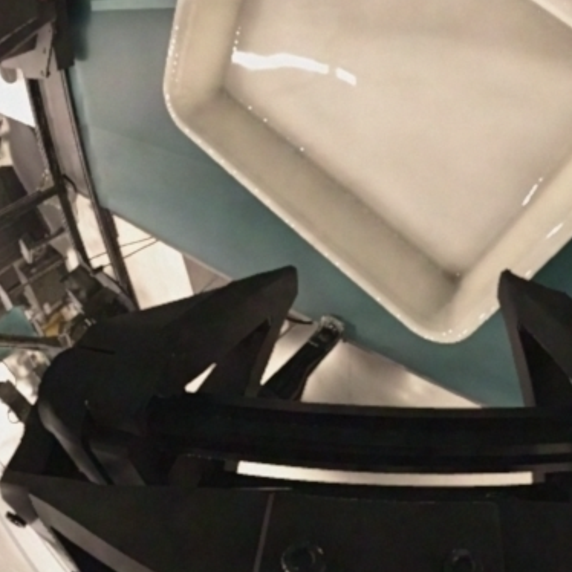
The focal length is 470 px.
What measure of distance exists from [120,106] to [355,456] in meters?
0.508

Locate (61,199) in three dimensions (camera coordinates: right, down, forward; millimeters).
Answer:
(-404, -146, 764)

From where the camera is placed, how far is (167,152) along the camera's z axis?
0.465 m

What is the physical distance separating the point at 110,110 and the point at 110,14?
12.1 cm

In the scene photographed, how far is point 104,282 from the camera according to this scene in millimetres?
775

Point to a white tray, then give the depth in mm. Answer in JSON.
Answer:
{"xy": [430, 123], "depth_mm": 253}

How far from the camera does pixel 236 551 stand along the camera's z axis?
53 mm

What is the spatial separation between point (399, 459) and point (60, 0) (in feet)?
1.919

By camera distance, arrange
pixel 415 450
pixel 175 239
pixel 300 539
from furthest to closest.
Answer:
pixel 175 239, pixel 415 450, pixel 300 539

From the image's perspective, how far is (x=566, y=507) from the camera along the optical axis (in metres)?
0.052

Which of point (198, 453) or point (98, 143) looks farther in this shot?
point (98, 143)

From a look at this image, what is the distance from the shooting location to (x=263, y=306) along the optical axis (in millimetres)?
135

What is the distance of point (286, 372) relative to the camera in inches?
15.71

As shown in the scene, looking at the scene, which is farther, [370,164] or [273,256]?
[273,256]

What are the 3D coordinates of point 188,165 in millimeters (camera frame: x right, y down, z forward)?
(-99, -117, 451)

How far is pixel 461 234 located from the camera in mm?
281

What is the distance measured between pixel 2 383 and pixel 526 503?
80.6 cm

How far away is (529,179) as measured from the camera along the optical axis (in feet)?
0.752
